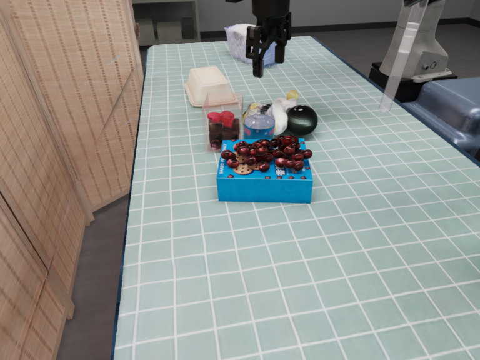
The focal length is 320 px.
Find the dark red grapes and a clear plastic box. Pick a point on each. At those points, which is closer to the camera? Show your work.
Dark red grapes: pixel (289, 145), depth ≈ 55.5 cm
Clear plastic box: pixel (220, 114), depth ≈ 64.0 cm
Depths: 55.5 < 64.0
Answer: dark red grapes
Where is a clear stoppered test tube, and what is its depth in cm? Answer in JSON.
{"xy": [387, 96], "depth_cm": 52.2}
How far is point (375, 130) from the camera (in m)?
0.77
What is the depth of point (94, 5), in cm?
118.9
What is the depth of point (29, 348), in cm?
90.7
